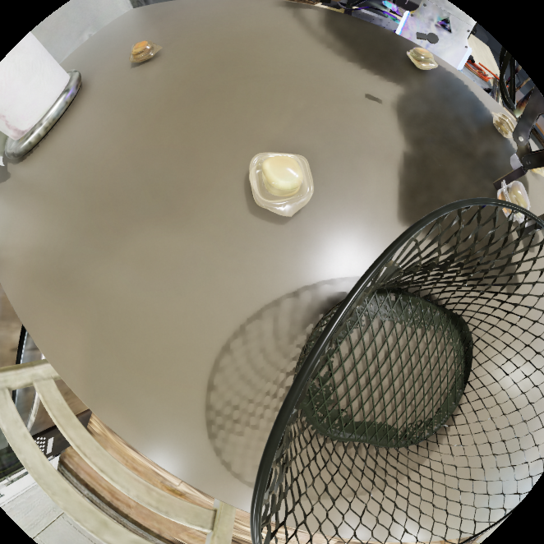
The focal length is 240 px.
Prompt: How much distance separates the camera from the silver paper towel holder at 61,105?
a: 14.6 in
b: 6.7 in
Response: b: 6.7 in

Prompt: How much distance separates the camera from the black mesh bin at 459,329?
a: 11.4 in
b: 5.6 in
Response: b: 5.6 in

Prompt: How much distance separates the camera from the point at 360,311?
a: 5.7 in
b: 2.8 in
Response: a: 5.7 in

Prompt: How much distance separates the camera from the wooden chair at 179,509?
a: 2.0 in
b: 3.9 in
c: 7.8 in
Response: c: 7.8 in

